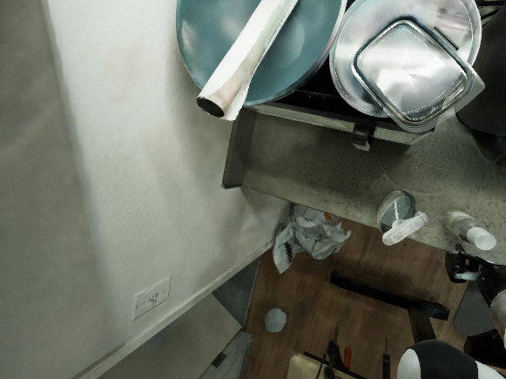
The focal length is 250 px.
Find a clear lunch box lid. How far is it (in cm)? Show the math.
Location: (421, 86)
Edges: (376, 29), (452, 114)
Span in pixels = √((452 - 376)² + (114 - 29)²) = 114 px
Actual span ≈ 18.6 cm
Depth = focal length × actual span / span in pixels = 250 × 18.6 / 114 = 40.8 cm
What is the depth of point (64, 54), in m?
0.347
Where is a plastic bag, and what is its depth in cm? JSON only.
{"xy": [327, 233], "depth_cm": 130.5}
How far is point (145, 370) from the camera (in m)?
1.366
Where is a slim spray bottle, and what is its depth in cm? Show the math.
Location: (462, 227)
Edges: (454, 234), (470, 216)
Span in pixels = √((470 - 454)² + (234 - 216)²) = 24 px
Actual span ≈ 5.3 cm
Depth = focal length × actual span / span in pixels = 250 × 5.3 / 24 = 55.2 cm
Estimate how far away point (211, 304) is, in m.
1.961
